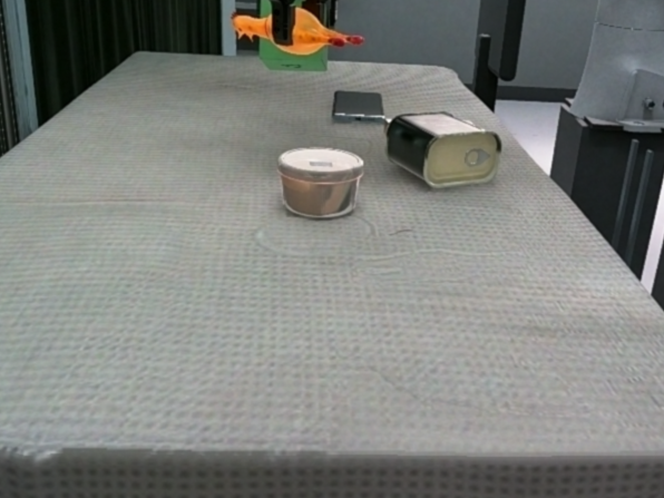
- How far does the luncheon meat can located at <423, 149> lie from the point of view of this shot? Tell me briefly.
- Depth: 0.809m.
- How much distance separates the camera from the orange rubber chicken located at <304, 41>? Tell me briefly.
- Around 0.727m.
- From where the camera stands, is the black smartphone located at <352, 106> or the point at <433, 370> closer? Tell me briefly.
- The point at <433, 370>, it seems.
- how far away is the round plastic tub located at <342, 194> from the camera in this shot
Tell me briefly.
- Approximately 0.724m.
- which is nearer, the point at <388, 422> or the point at <54, 202>
Tell me briefly.
- The point at <388, 422> is nearer the lens.
- Is the separation between the point at <468, 316> and the camera under 0.3m? Write 1 for yes and 0 for no.
- 0
